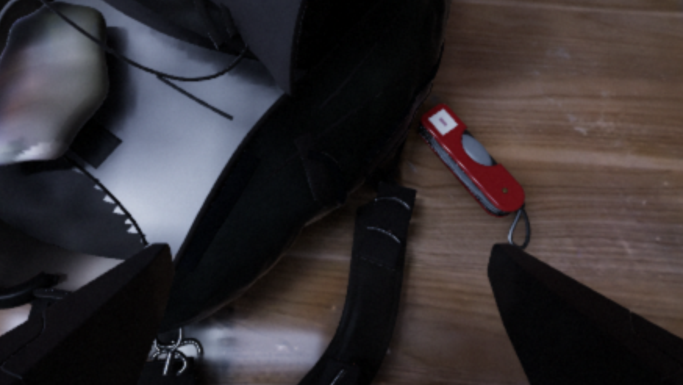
(1) Which of the two, the red knife at x=491, y=194 or the surface at x=327, y=124, is further from the camera? Answer in a sentence.
Solution: Comparing how far the red knife at x=491, y=194 and the surface at x=327, y=124 are from the camera, the farther is the red knife at x=491, y=194.
(2) Please tell me the depth of the surface at x=36, y=299 as seen from the camera. Roughly is fine. Answer in a sentence.
Solution: The distance from the camera to the surface at x=36, y=299 is 27 cm.
(3) Distance of the surface at x=341, y=180 from the lens? Roughly is fine. Answer in a sentence.
Solution: The depth at the surface at x=341, y=180 is 29 cm.
(4) What's the distance from my viewpoint to the surface at x=288, y=80? Roughly is fine. Answer in a sentence.
Solution: The surface at x=288, y=80 appears at a camera distance of 26 cm.
(5) The surface at x=404, y=52 — depth? Roughly is fine. Answer in a sentence.
Solution: The camera sees the surface at x=404, y=52 at a depth of 31 cm.
(6) How far is the red knife at x=491, y=194 from the surface at x=341, y=180? Roughly is fine. Answer in a sentence.
Solution: distance from the red knife at x=491, y=194 to the surface at x=341, y=180 is roughly 14 cm
